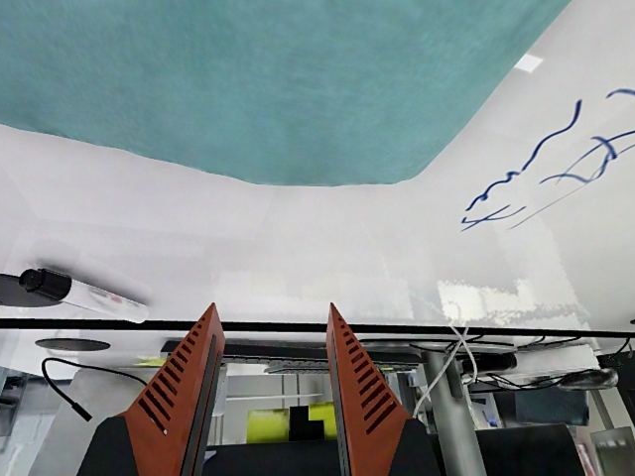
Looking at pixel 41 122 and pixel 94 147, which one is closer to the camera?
pixel 41 122

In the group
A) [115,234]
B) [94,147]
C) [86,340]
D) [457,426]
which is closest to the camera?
[94,147]

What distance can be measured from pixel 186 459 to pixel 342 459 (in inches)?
1.73

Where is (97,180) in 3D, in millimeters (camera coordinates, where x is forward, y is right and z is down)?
(151, -106, -27)

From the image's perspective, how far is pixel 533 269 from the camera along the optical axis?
304 mm

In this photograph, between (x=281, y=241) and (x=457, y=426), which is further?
(x=457, y=426)

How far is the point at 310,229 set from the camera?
0.210 meters

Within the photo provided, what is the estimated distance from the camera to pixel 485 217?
0.213 m

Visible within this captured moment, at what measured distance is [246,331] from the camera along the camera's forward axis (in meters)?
0.435

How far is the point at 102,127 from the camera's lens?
3.86 inches

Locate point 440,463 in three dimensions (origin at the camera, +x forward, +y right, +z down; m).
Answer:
(0.545, 0.196, 0.365)

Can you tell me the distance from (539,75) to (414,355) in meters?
0.546

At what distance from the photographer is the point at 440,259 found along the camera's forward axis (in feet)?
0.884

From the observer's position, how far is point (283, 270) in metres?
0.268

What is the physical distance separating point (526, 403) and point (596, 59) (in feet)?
4.732

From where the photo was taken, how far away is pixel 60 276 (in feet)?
0.754

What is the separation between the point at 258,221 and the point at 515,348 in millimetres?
627
